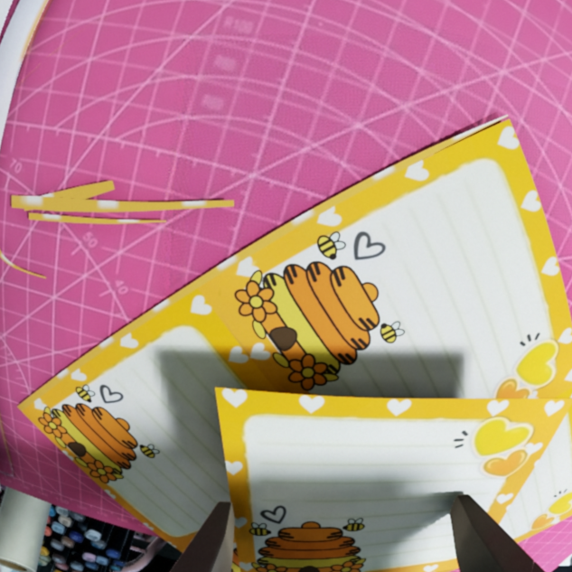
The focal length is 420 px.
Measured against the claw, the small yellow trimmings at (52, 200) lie left.
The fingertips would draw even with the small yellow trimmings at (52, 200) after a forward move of 0.02 m.
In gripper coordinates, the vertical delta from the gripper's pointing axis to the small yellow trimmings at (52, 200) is 0.09 m up.
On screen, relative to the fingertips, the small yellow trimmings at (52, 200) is higher.
